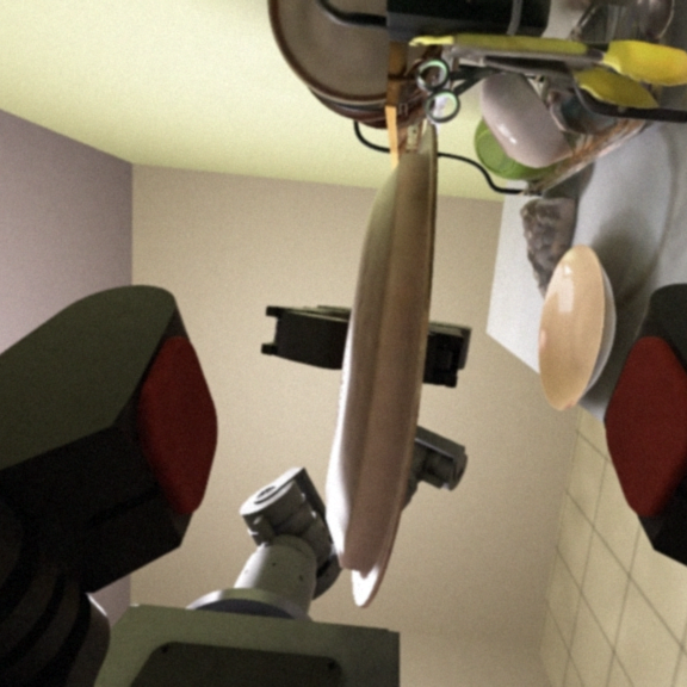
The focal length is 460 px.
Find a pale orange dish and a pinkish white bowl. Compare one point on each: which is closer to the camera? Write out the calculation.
Pale orange dish: pixel (569, 354), depth ≈ 74.4 cm
Pinkish white bowl: pixel (546, 144), depth ≈ 62.1 cm
Compare the depths: 62.1 < 74.4
Answer: pinkish white bowl
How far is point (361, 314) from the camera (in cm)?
18.1
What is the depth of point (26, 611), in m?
0.065
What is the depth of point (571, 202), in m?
0.798
